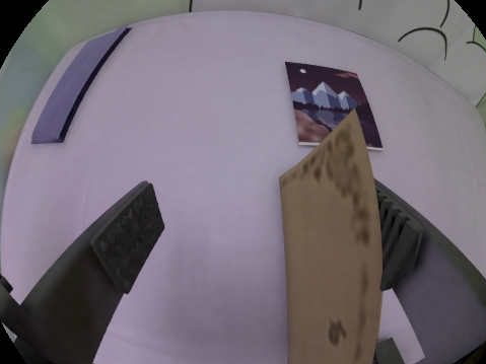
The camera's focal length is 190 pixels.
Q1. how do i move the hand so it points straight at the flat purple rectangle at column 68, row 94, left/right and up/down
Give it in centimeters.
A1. left: 24.6; up: 8.8

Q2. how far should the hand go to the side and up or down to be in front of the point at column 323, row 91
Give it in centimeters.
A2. right: 6.9; up: 5.3

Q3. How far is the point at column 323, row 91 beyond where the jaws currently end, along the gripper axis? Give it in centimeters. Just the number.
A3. 12.9

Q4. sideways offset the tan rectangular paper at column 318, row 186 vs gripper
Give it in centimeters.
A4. right: 3.1

